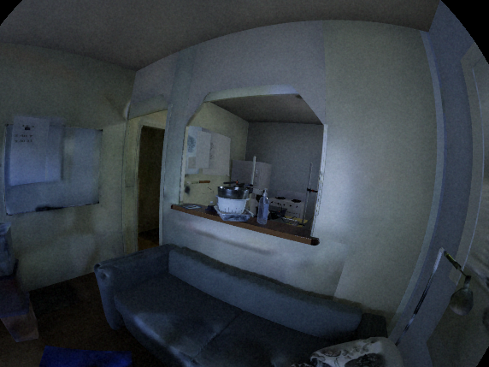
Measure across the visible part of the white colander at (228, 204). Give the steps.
True span: about 21.1 cm
Edge pixels: (218, 203), (245, 206)
Apparent span = sqrt((245 - 218)^2 + (206 - 203)^2) = 27 px
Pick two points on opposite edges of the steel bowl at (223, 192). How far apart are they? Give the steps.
True span: about 23.1 cm
Edge pixels: (217, 192), (248, 192)
Apparent span = 248 - 217 = 31 px
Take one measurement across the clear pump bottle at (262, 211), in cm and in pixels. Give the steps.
True span: about 20.9 cm
Edge pixels: (261, 224), (264, 196)
Apparent span = sqrt((264 - 261)^2 + (224 - 196)^2) = 28 px
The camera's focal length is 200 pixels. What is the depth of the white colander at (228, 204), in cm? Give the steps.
Depth = focal length * true span / apparent span = 200 * 21.1 / 27 = 156.3 cm
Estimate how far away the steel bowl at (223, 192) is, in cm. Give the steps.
Depth = focal length * true span / apparent span = 200 * 23.1 / 31 = 149.0 cm
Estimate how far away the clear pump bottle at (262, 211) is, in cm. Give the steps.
Depth = focal length * true span / apparent span = 200 * 20.9 / 28 = 149.3 cm
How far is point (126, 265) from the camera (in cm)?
141.5
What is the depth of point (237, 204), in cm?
150.3
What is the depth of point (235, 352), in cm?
96.6
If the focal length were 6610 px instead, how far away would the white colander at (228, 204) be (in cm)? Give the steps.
Depth = focal length * true span / apparent span = 6610 * 21.1 / 27 = 5165.6 cm
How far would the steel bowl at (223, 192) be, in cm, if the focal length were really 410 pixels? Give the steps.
Depth = focal length * true span / apparent span = 410 * 23.1 / 31 = 305.5 cm
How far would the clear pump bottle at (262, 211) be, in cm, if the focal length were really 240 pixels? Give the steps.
Depth = focal length * true span / apparent span = 240 * 20.9 / 28 = 179.1 cm
